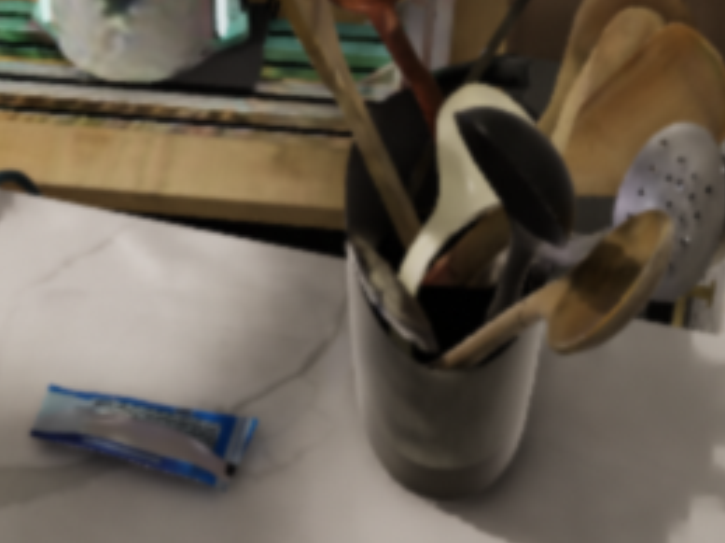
[INFO] real distance pixel (121, 102) to pixel (370, 404): 539 mm
[INFO] pixel (580, 188) distance from pixel (130, 104): 611 mm
[INFO] lens-to-pixel (121, 102) distance: 1443 mm
[INFO] closer one (pixel (569, 468), pixel (460, 6)): pixel (569, 468)
[INFO] camera range to pixel (580, 188): 923 mm
[INFO] viewer distance to pixel (130, 104): 1444 mm
[INFO] depth at pixel (370, 404): 992 mm
[INFO] depth to pixel (622, 524): 1007 mm
